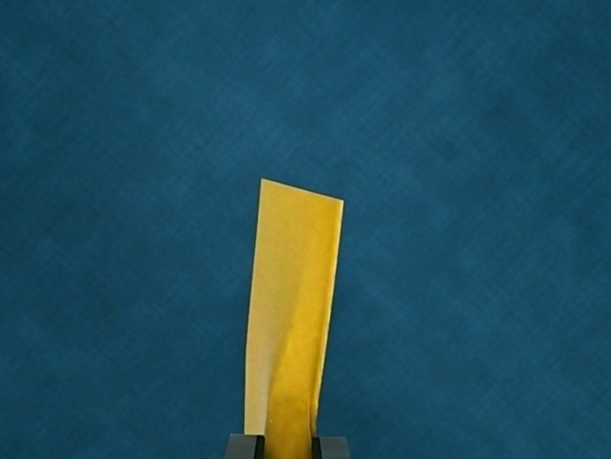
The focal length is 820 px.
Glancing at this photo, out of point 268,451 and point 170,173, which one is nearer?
point 268,451

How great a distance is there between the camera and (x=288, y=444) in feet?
0.479

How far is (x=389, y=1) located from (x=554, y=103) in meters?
0.059

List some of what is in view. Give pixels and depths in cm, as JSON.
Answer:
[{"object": "yellow strip", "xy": [283, 414], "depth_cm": 15.0}]

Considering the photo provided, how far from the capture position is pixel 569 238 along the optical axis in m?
0.258

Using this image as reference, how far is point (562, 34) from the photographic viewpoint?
0.248m

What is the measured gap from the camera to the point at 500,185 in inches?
10.03

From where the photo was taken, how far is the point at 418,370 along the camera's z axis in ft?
0.866

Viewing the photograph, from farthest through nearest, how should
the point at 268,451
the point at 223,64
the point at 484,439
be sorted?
1. the point at 484,439
2. the point at 223,64
3. the point at 268,451

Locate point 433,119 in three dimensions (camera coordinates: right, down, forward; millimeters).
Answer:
(39, -34, 251)

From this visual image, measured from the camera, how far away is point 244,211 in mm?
253

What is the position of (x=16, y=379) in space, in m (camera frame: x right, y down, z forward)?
(-0.093, 0.048, 0.260)

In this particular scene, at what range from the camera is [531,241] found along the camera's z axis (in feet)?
0.847

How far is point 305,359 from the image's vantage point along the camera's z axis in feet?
0.515

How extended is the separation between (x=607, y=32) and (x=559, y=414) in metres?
0.122

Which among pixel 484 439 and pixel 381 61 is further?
pixel 484 439

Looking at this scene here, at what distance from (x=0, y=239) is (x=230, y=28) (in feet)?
0.315

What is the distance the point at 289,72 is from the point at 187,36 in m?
0.032
